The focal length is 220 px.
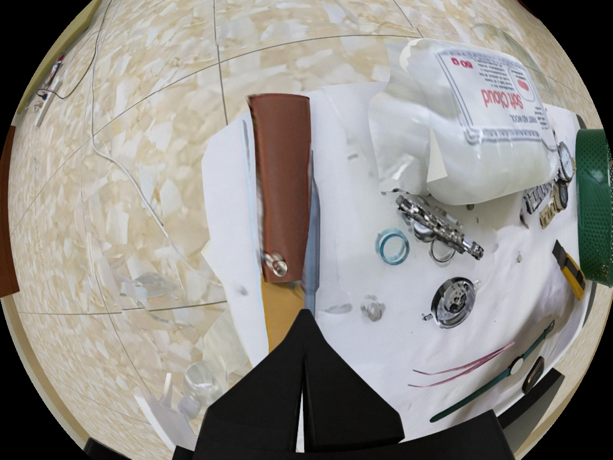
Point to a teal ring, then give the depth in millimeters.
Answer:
(383, 256), 113 millimeters

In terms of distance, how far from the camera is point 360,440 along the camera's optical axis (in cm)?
2.7

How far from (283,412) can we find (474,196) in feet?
0.347

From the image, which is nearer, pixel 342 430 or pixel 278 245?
pixel 342 430

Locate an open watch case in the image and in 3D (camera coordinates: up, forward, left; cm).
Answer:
(447, 311), at (-5.4, 11.5, -9.3)

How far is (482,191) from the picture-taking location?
73mm

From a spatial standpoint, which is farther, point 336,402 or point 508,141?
point 508,141

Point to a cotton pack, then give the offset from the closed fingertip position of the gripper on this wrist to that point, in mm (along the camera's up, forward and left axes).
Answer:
(500, 124), offset (98, -39, -97)

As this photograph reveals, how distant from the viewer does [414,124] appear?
8.2cm

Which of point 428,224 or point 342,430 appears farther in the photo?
point 428,224

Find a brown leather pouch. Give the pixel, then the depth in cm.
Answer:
(288, 191), 10.2 cm

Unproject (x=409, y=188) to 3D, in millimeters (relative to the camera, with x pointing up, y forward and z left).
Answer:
(22, 106, -55)

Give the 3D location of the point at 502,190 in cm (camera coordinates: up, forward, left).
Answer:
(1.9, 7.4, -9.5)

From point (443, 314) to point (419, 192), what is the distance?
0.268ft

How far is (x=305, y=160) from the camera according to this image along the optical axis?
0.103 meters

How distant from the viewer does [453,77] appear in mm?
66

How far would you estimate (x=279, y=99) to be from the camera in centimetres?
9.9

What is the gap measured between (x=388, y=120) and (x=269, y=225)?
7.6 cm

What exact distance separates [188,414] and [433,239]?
0.272 metres

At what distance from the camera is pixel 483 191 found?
7.3cm

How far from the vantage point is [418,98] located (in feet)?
0.251
